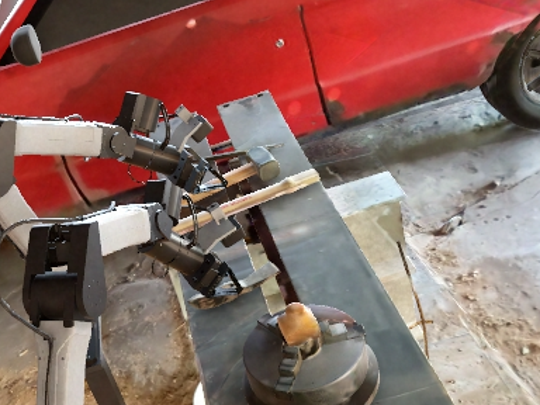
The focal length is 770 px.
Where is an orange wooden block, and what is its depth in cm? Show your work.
Location: (296, 328)
Edges: (288, 305), (306, 341)
Span in the image = √((306 − 288)² + (341 − 305)²) = 40 px
Physical span ≈ 5.8 cm
Depth = focal length × physical span ÷ span in the image = 770 × 5.8 ÷ 40 = 111.7 cm
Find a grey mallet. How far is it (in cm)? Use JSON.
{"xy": [263, 161], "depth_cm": 168.6}
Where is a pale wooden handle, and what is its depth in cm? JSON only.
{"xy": [272, 191], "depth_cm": 162.1}
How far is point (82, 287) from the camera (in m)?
0.962
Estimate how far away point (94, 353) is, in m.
1.357
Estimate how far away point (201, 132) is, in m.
1.426
